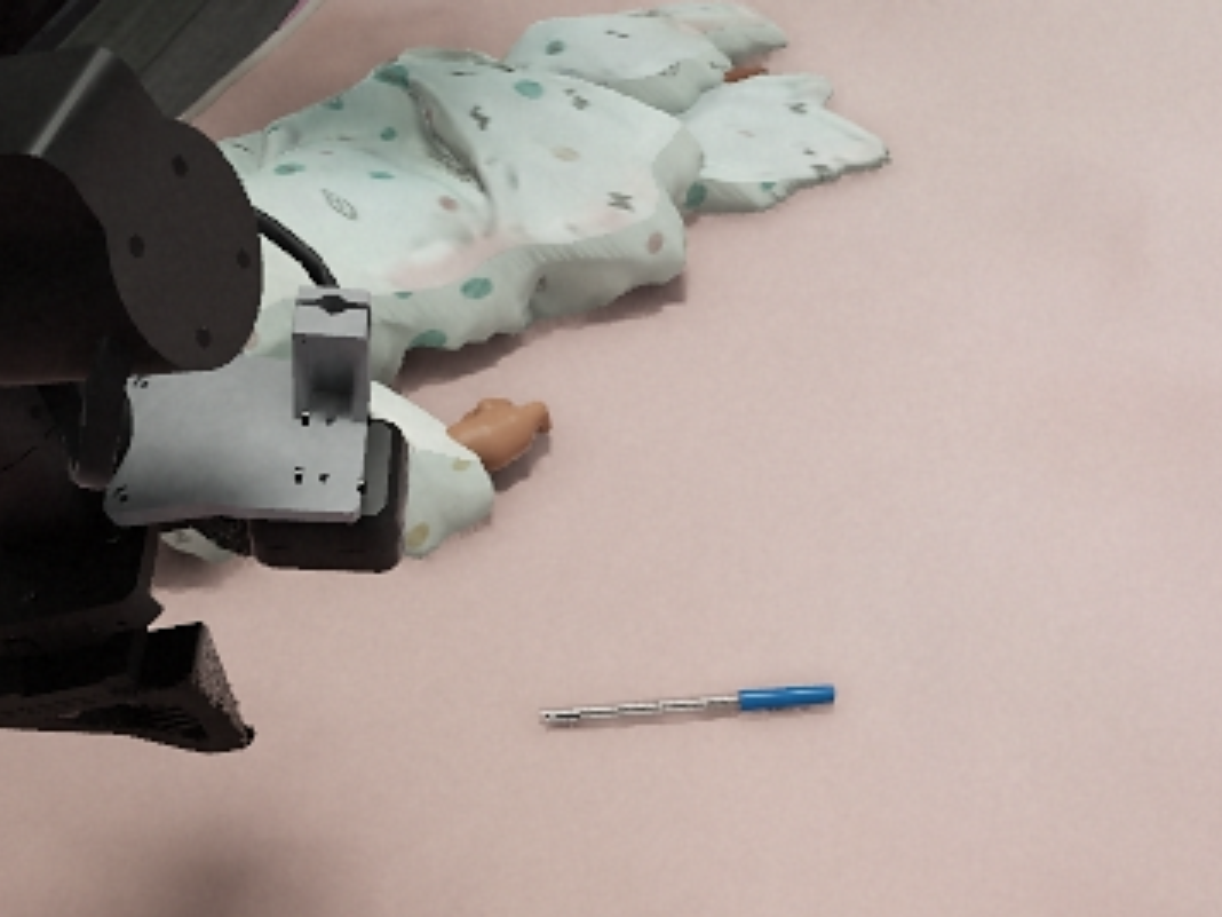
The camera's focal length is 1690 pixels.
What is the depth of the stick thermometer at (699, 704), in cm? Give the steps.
Real size ≈ 12.5 cm
Edges: (539, 719), (833, 692)
Size in pixels = √((833 - 539)² + (719 - 692)²) = 295 px
Distance from the camera = focal length · real size / size in pixels = 1690 · 12.5 / 295 = 71.6 cm
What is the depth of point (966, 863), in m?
0.691
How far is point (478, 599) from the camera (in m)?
0.745
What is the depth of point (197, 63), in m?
2.052
